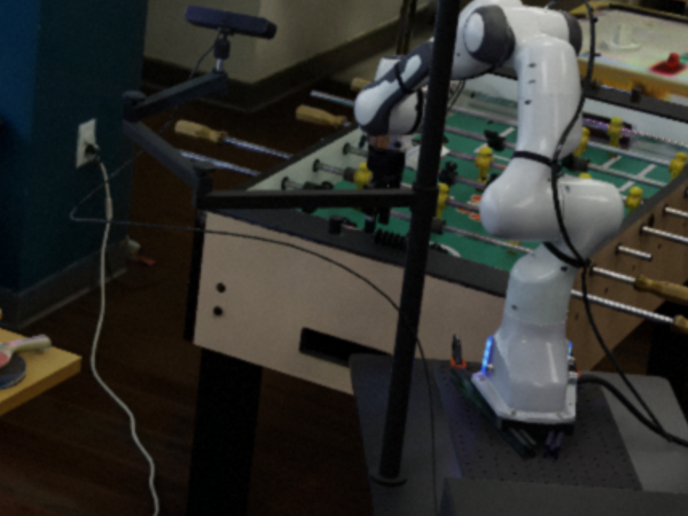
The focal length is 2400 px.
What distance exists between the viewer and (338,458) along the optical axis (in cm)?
578.6

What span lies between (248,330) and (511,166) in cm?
95.2

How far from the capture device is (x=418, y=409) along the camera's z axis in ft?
13.94

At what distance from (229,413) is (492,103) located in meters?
1.35

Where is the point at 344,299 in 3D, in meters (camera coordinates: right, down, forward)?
(0.002, 0.083, 4.757)

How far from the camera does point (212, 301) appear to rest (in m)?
4.90

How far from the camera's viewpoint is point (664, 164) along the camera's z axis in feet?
18.21

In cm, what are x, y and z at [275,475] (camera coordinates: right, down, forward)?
(-16.2, 51.3, 567.2)

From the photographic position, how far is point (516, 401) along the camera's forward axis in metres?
4.14

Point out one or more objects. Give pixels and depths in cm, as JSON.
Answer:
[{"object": "defence rod", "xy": [642, 285], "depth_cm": 482.7}]

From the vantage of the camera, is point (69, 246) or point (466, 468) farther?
point (69, 246)

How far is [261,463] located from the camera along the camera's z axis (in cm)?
571.7

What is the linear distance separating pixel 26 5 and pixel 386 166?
1648 millimetres

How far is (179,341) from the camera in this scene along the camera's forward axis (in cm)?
631.7

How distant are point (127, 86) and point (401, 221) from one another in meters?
1.48

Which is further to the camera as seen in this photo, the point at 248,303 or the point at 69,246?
the point at 69,246

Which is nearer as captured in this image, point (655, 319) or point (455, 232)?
point (655, 319)

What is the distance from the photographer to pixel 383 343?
4747 millimetres
